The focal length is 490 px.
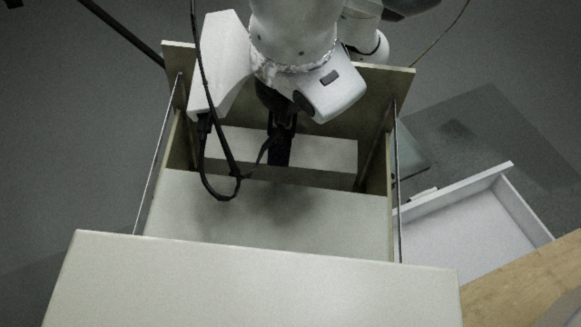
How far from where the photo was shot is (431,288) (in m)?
0.480

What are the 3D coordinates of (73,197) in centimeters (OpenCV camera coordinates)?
(-102.3, 16.1, 233.7)

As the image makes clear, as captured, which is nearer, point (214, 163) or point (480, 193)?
point (214, 163)

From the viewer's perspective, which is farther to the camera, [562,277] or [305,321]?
[562,277]

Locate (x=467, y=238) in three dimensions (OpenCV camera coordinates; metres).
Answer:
(0.553, 0.233, 1.540)

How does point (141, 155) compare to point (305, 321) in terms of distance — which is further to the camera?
point (141, 155)

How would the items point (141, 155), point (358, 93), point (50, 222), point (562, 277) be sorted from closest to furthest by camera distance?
point (358, 93) < point (562, 277) < point (50, 222) < point (141, 155)

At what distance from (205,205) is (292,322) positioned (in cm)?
21.3

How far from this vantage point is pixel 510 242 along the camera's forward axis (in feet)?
5.060

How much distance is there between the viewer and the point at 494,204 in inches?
63.57

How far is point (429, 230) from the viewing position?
1546 mm

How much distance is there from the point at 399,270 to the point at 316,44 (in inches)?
9.17

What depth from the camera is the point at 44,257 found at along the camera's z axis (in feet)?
7.109

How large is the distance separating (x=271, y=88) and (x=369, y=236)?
0.220 meters

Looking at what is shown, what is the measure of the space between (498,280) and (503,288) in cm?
2.3

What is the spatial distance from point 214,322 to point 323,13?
289 mm

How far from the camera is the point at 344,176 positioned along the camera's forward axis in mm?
734

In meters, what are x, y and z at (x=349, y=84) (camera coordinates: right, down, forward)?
(0.060, -0.079, 0.498)

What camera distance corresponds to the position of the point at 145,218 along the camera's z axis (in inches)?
90.76

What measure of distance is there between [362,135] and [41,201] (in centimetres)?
200.0

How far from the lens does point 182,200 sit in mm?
613

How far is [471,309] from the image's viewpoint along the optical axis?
4.160ft

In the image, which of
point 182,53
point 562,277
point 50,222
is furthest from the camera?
point 50,222
